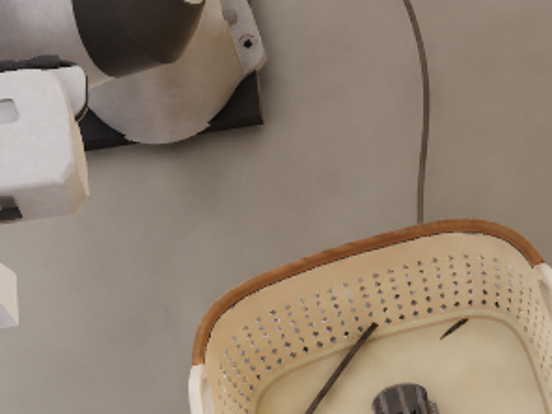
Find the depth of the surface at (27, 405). 5.9 ft.
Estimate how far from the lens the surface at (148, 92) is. 5.9 ft.
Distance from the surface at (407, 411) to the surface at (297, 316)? 0.4 ft.
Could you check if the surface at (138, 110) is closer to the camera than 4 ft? No.
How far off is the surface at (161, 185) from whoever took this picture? 6.2 ft.
